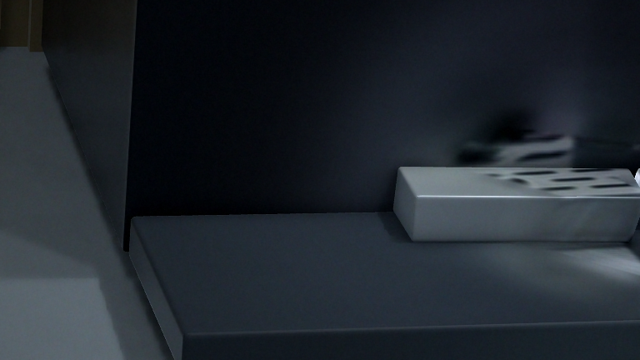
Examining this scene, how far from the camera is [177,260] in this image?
3.958ft

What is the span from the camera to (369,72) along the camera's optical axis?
1267 mm

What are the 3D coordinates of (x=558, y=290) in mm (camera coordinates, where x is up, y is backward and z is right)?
(-60, -1212, 130)

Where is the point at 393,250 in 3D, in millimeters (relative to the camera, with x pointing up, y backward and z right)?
(-39, -1246, 41)

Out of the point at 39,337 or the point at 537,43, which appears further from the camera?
the point at 537,43

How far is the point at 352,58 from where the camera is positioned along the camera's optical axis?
126.1cm

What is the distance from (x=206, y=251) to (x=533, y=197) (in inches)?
7.51

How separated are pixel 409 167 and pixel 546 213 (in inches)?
3.32

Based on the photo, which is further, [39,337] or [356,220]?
[356,220]

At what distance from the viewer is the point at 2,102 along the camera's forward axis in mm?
1524

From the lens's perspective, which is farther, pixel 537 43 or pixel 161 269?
pixel 537 43

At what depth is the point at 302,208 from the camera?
1.290 m

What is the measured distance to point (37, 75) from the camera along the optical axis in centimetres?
158.0

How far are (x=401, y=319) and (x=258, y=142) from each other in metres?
0.163

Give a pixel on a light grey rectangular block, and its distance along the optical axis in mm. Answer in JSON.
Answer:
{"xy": [547, 209], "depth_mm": 1269}

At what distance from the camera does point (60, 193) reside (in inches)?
54.52

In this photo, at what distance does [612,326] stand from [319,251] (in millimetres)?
169

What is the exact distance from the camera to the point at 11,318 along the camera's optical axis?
1.217m
